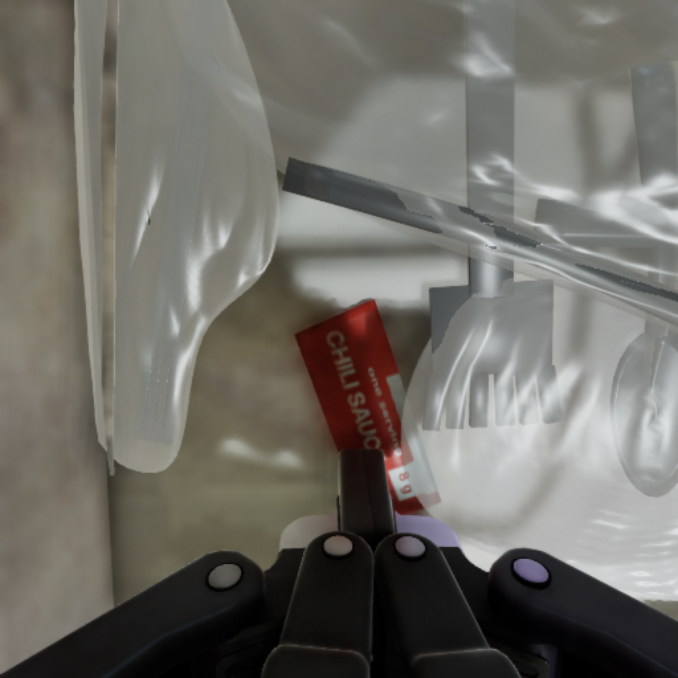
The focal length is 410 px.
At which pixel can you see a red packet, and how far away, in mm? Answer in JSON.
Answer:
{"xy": [348, 358], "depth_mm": 118}

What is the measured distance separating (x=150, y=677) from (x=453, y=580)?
0.142ft

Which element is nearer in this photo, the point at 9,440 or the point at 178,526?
the point at 9,440

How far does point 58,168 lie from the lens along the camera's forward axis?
9.8cm

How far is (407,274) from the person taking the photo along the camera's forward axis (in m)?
0.117

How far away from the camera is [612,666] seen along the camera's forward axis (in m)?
0.052

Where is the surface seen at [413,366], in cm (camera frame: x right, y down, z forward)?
(2.3, 0.8, 12.2)

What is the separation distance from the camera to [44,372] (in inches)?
3.82

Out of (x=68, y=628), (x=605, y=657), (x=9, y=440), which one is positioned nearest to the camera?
(x=605, y=657)

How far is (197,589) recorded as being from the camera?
0.060m

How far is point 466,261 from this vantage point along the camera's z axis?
0.117 m

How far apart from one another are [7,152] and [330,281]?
77mm

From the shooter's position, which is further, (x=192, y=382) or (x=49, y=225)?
(x=192, y=382)

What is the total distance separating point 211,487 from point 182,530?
0.059ft

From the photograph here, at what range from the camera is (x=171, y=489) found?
12.9cm

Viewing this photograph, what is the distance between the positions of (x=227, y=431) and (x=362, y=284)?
61 millimetres

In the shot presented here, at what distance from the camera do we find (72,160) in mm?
103

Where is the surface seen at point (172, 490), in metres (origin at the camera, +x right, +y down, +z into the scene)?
(-0.053, 0.048, 0.129)
